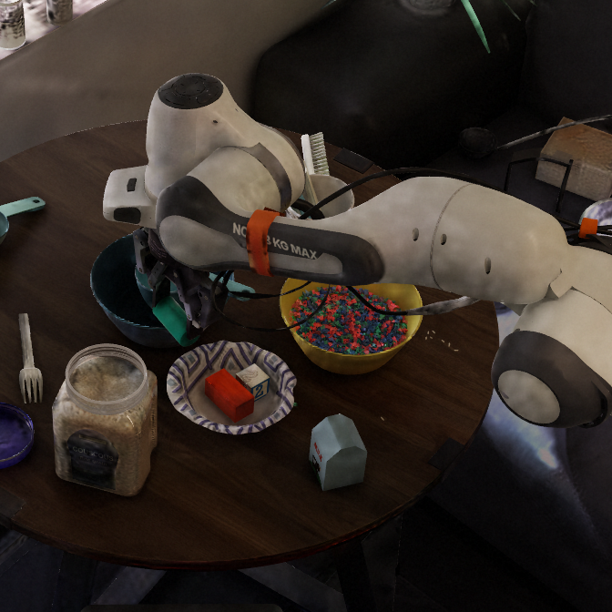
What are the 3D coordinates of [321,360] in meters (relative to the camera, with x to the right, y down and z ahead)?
(0.019, 0.066, 2.412)

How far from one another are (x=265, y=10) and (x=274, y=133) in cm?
157.9

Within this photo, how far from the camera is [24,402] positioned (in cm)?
238.2

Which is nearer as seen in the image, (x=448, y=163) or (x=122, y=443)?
(x=122, y=443)

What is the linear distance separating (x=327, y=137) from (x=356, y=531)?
1.511 metres

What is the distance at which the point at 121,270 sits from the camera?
2.510m

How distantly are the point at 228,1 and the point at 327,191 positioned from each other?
1.090m

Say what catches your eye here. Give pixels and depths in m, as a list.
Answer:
- white patterned bowl (267, 413): 2.389 m
- green cylinder (169, 308): 2.339 m
- yellow bowl (347, 366): 2.408 m

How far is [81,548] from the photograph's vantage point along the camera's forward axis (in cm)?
224.2

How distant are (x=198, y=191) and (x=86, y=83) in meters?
1.374

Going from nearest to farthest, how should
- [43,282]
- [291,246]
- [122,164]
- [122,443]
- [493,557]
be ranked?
[291,246] < [122,443] < [43,282] < [122,164] < [493,557]

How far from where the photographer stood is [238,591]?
2741 millimetres

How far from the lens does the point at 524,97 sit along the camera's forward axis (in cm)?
391.4

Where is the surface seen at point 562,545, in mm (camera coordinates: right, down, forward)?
(436, 408, 3385)

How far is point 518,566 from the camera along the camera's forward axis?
3.613 meters

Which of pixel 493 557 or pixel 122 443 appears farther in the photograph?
pixel 493 557

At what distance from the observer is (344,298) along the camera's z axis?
8.202 feet

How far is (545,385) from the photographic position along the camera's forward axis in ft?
6.189
